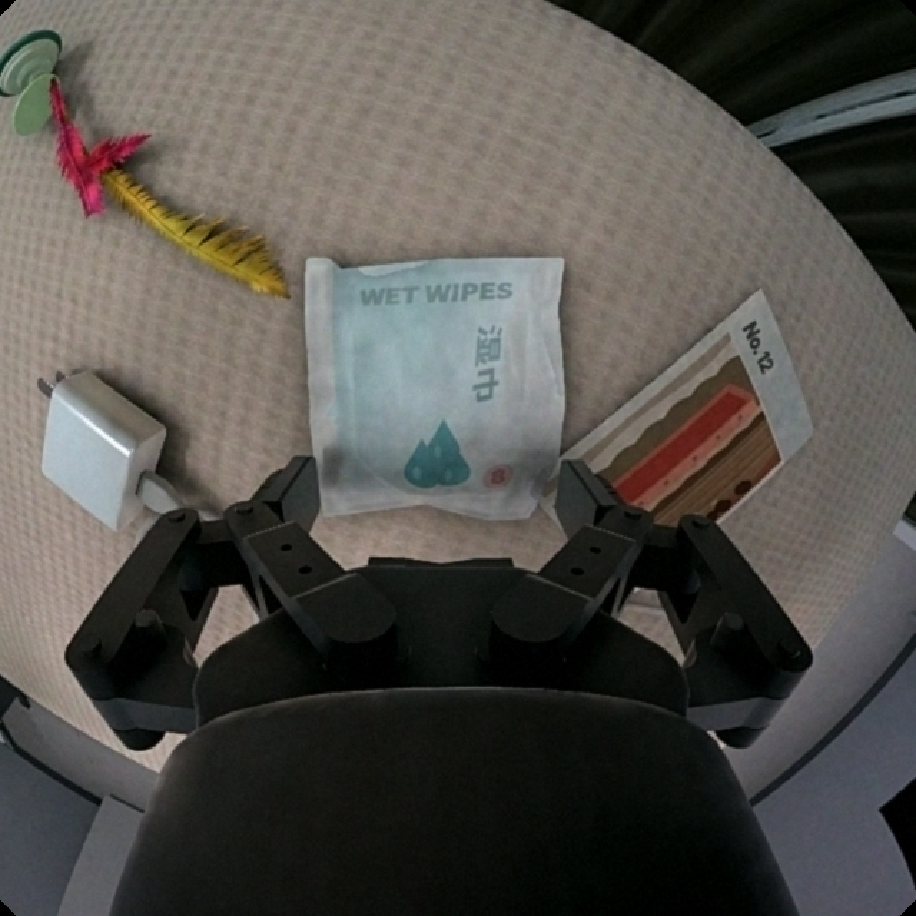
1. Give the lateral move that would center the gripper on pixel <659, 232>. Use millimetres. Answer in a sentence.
I need to move sideways to line up with pixel <659, 232>, and the move is 85 millimetres to the right.
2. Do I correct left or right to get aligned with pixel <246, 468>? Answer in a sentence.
In the photo, pixel <246, 468> is found to the left of the gripper.
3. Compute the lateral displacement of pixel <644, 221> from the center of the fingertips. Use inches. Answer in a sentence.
The lateral move that lines the hand up with pixel <644, 221> is 3.1 inches to the right.
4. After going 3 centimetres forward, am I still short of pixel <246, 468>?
no
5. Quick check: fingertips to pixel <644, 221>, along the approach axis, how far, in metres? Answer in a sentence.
The remaining forward travel before the fingers are even with pixel <644, 221> is 0.017 metres.
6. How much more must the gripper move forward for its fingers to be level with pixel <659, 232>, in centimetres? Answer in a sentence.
The forward offset of pixel <659, 232> from the gripper's fingertips along the gripper's pointing direction is 1.7 centimetres.
